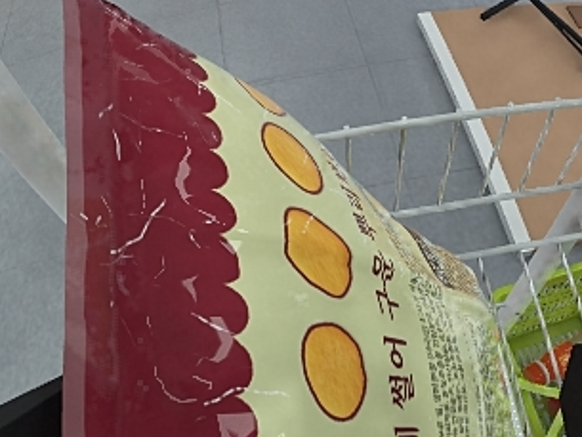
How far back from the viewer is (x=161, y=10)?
178.5 cm

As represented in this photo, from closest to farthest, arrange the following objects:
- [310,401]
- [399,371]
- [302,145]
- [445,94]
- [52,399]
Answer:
1. [52,399]
2. [310,401]
3. [399,371]
4. [302,145]
5. [445,94]

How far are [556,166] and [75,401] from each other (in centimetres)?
142.2

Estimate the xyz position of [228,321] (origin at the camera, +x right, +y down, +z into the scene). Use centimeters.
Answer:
(-1.1, 1.8, 10.2)

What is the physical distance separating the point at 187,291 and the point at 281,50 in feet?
5.26

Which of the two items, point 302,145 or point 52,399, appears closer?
point 52,399

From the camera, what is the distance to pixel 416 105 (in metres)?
1.48

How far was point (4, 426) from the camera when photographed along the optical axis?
6.9 cm

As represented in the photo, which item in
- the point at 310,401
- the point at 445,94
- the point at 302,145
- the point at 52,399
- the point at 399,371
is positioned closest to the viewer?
the point at 52,399

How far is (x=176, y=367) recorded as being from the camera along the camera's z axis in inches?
3.64

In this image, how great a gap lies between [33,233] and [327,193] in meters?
1.46

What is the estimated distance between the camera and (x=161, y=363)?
0.09 meters

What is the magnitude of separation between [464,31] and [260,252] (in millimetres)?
1623

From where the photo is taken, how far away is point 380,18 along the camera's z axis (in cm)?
165.3

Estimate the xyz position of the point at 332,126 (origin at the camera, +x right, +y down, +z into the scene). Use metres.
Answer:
(0.106, -0.236, 1.470)

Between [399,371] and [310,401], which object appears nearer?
[310,401]

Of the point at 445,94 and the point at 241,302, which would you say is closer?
the point at 241,302

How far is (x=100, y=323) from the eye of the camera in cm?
8.4

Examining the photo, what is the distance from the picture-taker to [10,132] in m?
0.18

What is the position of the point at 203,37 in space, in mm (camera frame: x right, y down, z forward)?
(-270, -554, 1692)

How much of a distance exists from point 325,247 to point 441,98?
1.45 metres

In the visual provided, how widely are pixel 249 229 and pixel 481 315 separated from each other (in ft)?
0.34

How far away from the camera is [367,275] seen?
0.14 m
